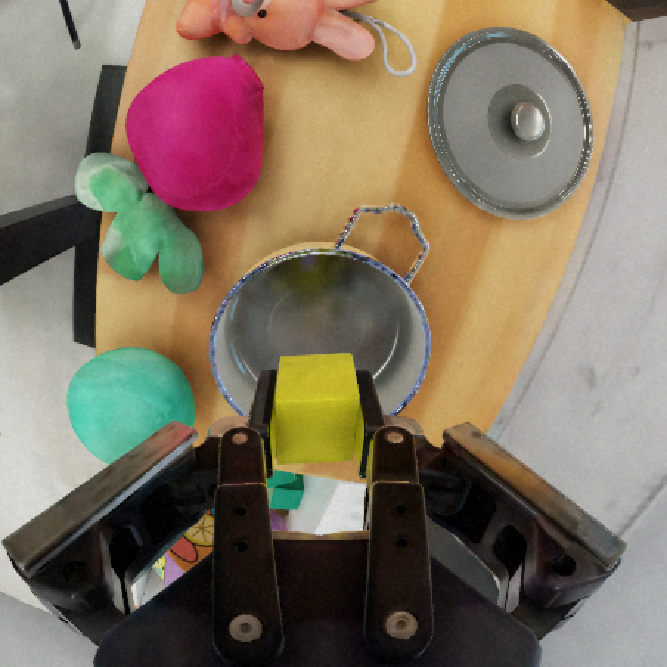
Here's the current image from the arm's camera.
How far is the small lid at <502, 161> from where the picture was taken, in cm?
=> Somewhere near 16.6 centimetres.
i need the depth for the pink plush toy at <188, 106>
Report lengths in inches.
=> The camera is 4.3 inches from the pink plush toy at <188, 106>.
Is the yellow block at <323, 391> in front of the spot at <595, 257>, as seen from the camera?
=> Yes.
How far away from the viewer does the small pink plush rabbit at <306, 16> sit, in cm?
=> The depth is 11.5 centimetres.
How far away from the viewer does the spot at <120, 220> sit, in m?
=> It's roughly 0.161 metres from the lens.
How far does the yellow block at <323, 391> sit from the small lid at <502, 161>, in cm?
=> About 13.7 centimetres apart.
